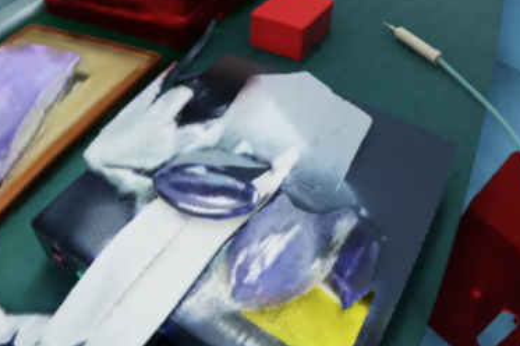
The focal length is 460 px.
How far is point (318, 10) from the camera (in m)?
0.518
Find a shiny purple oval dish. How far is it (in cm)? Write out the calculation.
Position in the image: (223, 190)
Opposite edges: (152, 182), (258, 200)
Size in the image = √((258 - 152)² + (200 - 182)²) = 108 px
Actual size ≈ 7.2 cm
Depth = focal length · actual size / size in the image = 460 · 7.2 / 108 = 30.7 cm
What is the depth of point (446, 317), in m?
0.898
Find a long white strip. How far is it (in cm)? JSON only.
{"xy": [105, 331], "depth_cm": 24.5}
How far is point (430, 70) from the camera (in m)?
0.520
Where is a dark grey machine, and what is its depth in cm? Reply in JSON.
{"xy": [329, 343], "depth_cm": 24.1}
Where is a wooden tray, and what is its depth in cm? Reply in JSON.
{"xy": [105, 62], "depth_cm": 50.2}
